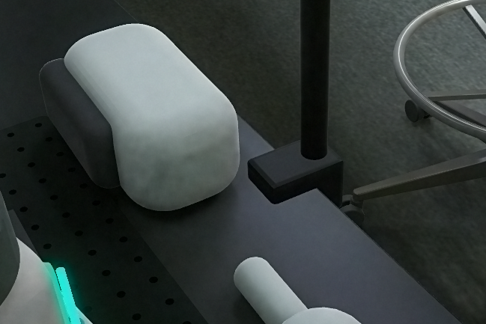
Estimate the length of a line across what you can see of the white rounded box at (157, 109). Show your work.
Real span ≈ 11.8 cm
Edges: (80, 163), (206, 77)
Span in the image = √((206 − 80)² + (163 − 77)²) = 153 px
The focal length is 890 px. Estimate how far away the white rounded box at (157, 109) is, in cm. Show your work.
Distance from the camera = focal length × real span / span in the image = 890 × 11.8 / 153 = 68.6 cm
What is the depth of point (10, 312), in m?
0.451
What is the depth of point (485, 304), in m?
1.719
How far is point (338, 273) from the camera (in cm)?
64.5
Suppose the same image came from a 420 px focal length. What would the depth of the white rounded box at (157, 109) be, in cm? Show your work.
Distance from the camera = focal length × real span / span in the image = 420 × 11.8 / 153 = 32.4 cm
